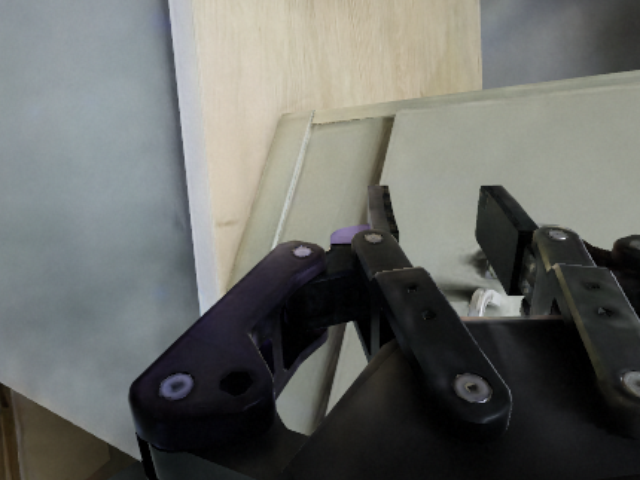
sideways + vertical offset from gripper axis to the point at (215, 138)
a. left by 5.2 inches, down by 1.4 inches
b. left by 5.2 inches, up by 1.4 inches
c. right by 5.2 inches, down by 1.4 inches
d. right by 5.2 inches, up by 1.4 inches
a.
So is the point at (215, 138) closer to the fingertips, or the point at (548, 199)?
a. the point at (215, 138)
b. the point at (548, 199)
b.
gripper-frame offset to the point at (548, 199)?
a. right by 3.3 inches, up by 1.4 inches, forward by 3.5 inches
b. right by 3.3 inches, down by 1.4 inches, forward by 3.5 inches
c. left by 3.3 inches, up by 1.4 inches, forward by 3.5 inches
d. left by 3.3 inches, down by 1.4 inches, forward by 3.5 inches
b.
